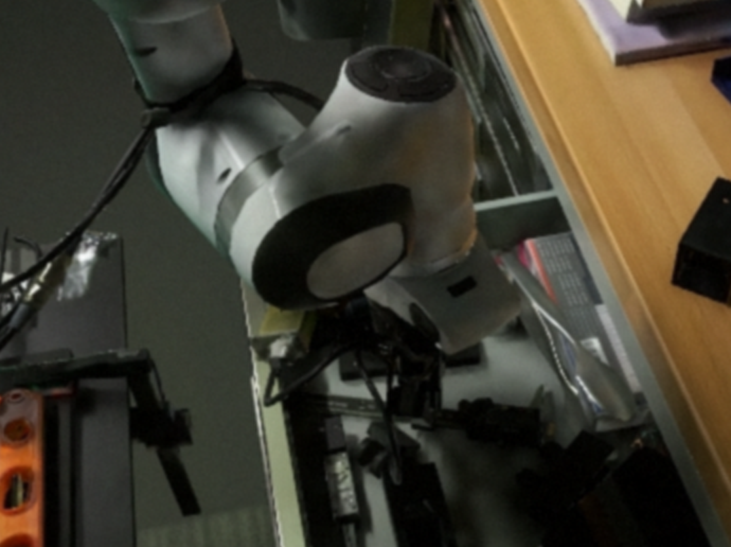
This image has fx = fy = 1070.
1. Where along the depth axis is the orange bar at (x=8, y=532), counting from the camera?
812 mm
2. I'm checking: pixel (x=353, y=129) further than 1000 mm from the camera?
No
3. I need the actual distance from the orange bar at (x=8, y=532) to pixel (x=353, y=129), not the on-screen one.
415 mm
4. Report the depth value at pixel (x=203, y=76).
671 mm
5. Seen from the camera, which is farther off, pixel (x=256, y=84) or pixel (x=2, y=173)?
Pixel (x=2, y=173)
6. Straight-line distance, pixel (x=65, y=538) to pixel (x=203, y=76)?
377 mm
